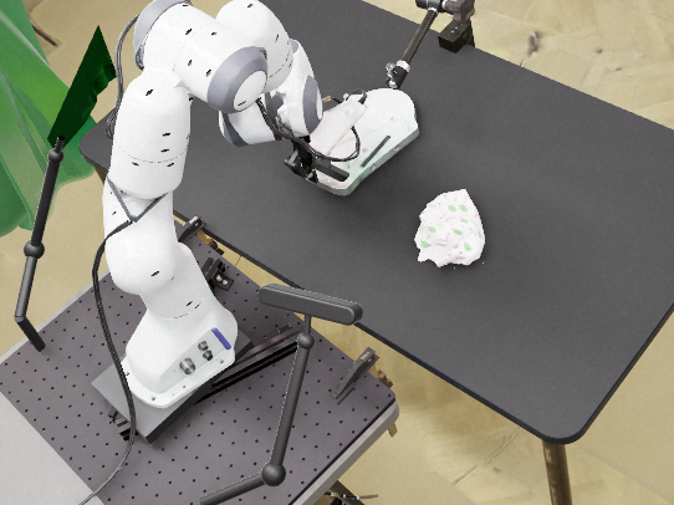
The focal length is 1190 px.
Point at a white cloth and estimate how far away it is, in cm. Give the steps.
Position in the image: (437, 240)
Endpoints: (415, 235), (481, 224)
Apparent size = √((481 − 415)² + (235 − 224)²) = 67 px
True size ≈ 12.9 cm
Distance = focal length × true size ÷ apparent size = 1190 × 12.9 ÷ 67 = 229.1 cm
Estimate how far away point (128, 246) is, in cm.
182.6
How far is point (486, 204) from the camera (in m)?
2.316
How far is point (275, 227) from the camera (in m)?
2.375
